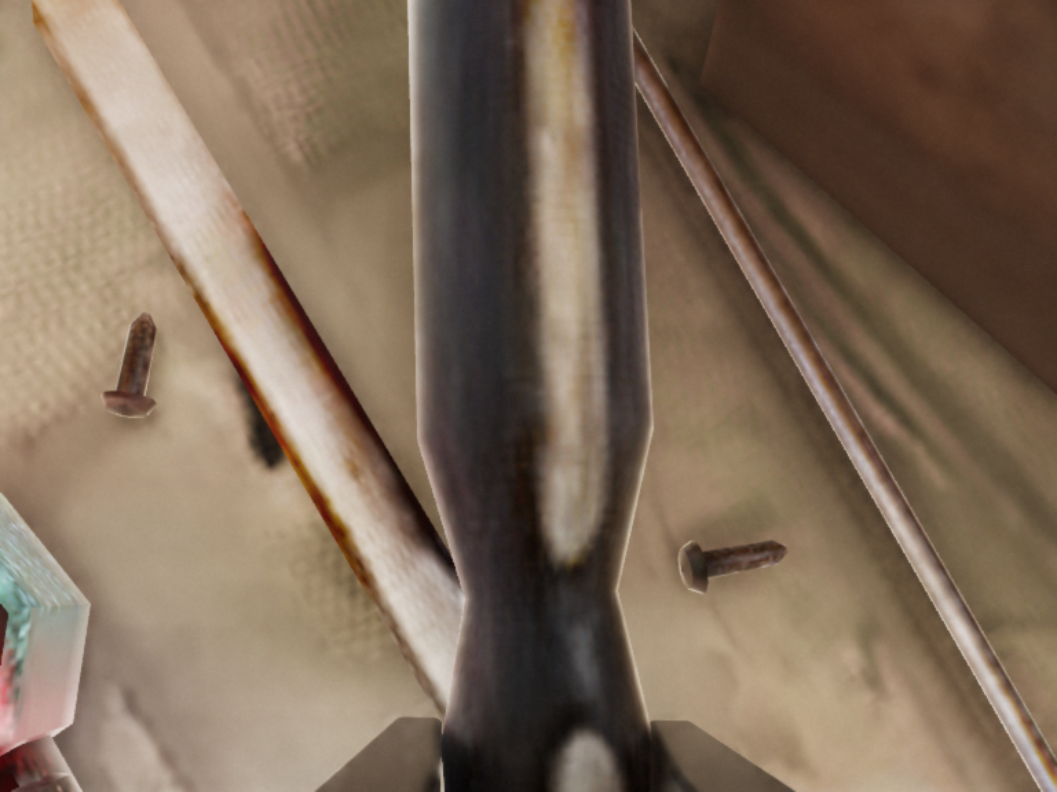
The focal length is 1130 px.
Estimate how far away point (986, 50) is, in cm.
12.3
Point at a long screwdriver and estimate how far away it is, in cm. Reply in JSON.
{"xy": [798, 348], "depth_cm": 15.2}
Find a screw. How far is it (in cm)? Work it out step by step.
Pixel: (702, 564)
Endpoints: (678, 566), (777, 565)
Span in pixels = √((777 - 678)² + (566 - 565)²) = 99 px
Actual span ≈ 1.4 cm
Depth = focal length × actual span / span in pixels = 1130 × 1.4 / 99 = 16.0 cm
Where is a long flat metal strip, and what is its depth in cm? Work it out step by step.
Pixel: (315, 385)
Endpoints: (233, 365), (310, 320)
Span in pixels = √((310 - 233)² + (365 - 320)²) = 89 px
Actual span ≈ 1.2 cm
Depth = focal length × actual span / span in pixels = 1130 × 1.2 / 89 = 15.2 cm
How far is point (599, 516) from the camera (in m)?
0.10
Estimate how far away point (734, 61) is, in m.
0.16
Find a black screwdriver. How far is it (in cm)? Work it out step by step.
Pixel: (527, 685)
Endpoints: (417, 398), (652, 393)
Span in pixels = √((652 - 417)² + (398 - 393)²) = 235 px
Actual span ≈ 2.1 cm
Depth = focal length × actual span / span in pixels = 1130 × 2.1 / 235 = 10.1 cm
